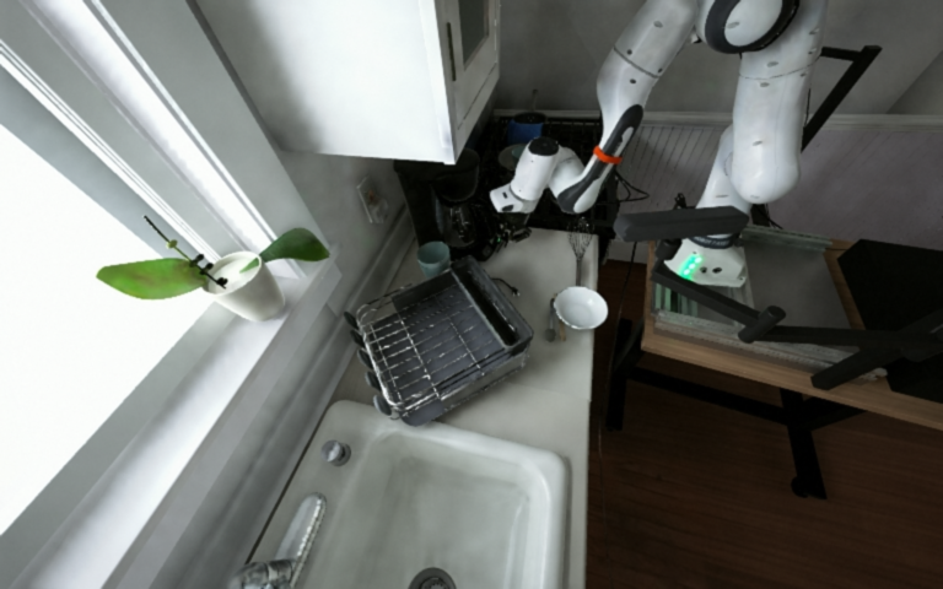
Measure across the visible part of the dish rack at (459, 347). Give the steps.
Actual size ≈ 32.5 cm
Edge pixels: (414, 284), (464, 401)
Size in pixels = √((464 - 414)² + (401 - 284)²) = 127 px
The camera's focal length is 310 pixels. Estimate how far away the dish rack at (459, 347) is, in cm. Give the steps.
Distance = focal length × actual size / size in pixels = 310 × 32.5 / 127 = 79.3 cm
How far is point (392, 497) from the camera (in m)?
0.775
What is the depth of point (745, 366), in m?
0.847
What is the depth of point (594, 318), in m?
0.840
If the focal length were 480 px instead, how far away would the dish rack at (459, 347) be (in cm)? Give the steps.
Distance = focal length × actual size / size in pixels = 480 × 32.5 / 127 = 122.8 cm
